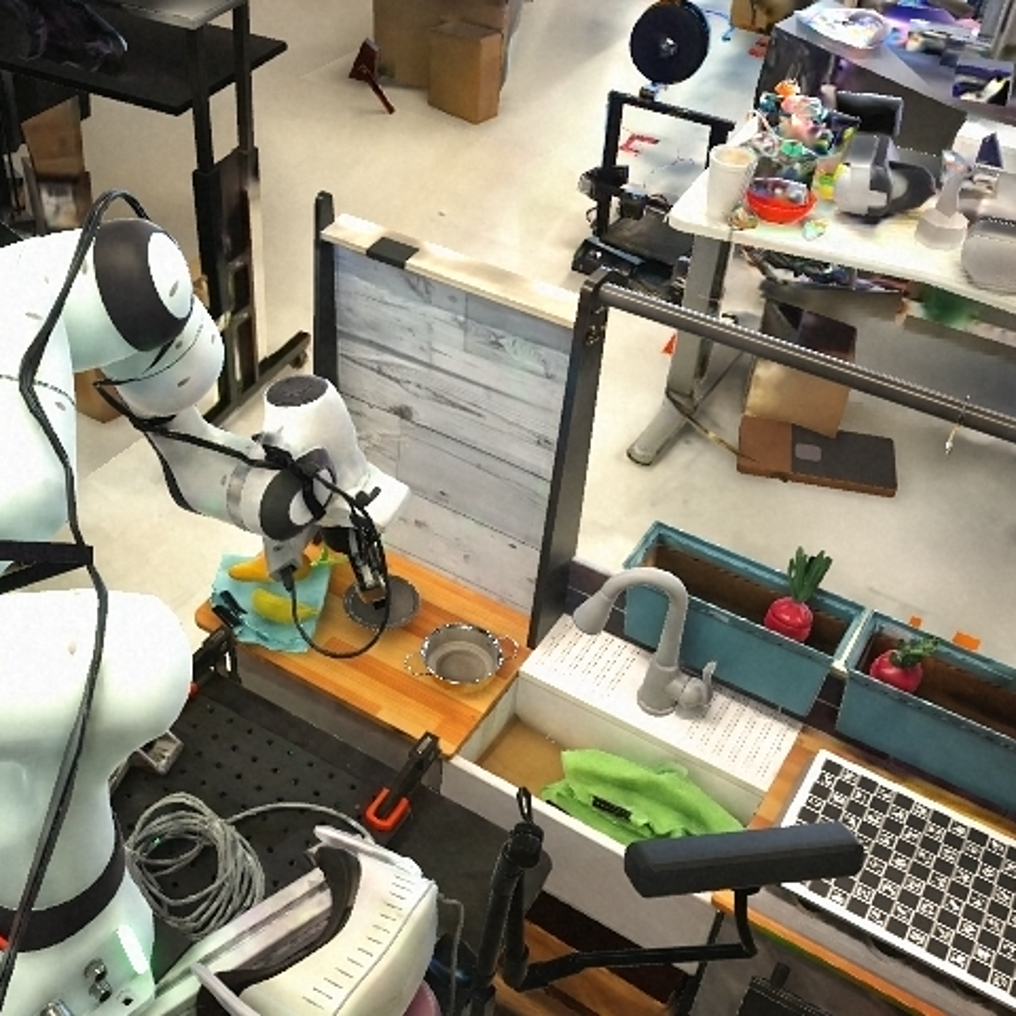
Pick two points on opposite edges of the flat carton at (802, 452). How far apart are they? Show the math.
Real size ≈ 33.9 cm
Endpoints: (739, 442), (895, 468)
Apparent size = √((895 - 739)² + (468 - 442)²) = 158 px
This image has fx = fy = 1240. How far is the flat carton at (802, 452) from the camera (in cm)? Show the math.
Distance = focal length · real size / apparent size = 1240 · 33.9 / 158 = 266.1 cm
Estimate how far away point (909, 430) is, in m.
2.88
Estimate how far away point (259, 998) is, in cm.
92.9
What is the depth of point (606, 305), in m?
1.28
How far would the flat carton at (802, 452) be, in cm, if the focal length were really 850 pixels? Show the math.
Distance = focal length · real size / apparent size = 850 · 33.9 / 158 = 182.4 cm
